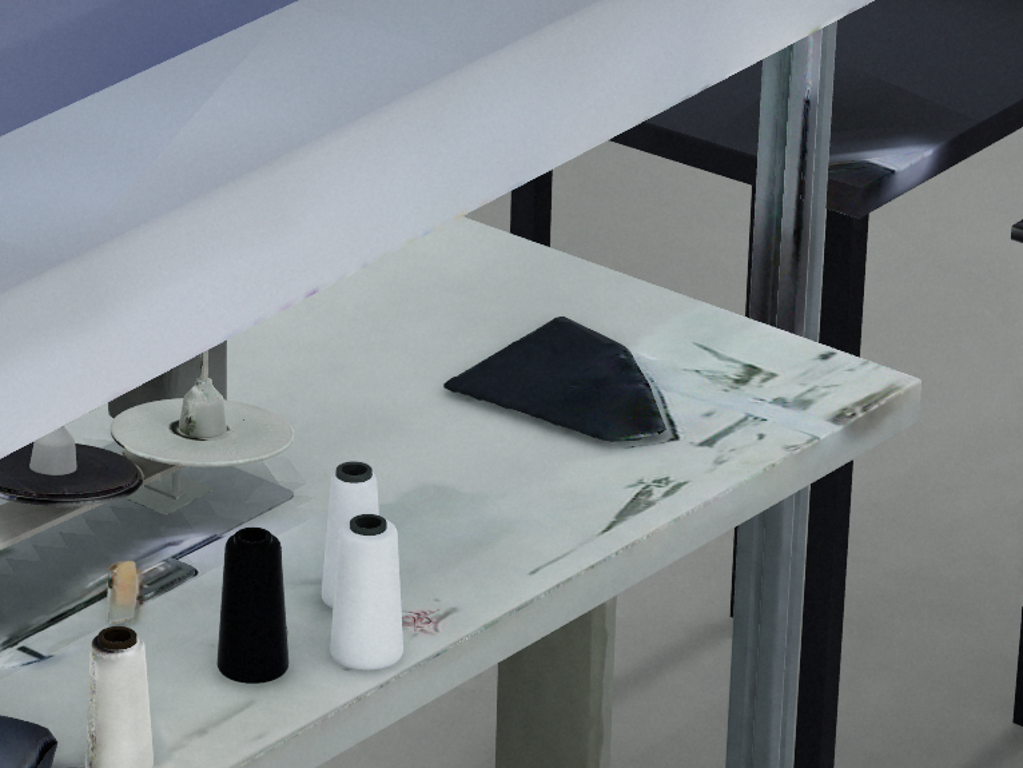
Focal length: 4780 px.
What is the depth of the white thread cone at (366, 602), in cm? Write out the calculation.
Real size ≈ 11.8 cm
Opposite edges: (366, 514), (366, 669)
Size in pixels = 669 − 514 = 155 px
Depth = focal length × real size / size in pixels = 4780 × 11.8 / 155 = 363.9 cm
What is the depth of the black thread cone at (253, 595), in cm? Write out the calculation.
Real size ≈ 11.8 cm
Opposite edges: (253, 527), (253, 683)
Size in pixels = 683 − 527 = 156 px
Depth = focal length × real size / size in pixels = 4780 × 11.8 / 156 = 361.6 cm
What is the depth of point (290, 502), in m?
3.87
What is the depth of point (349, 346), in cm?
413.4
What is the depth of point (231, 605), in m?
3.58
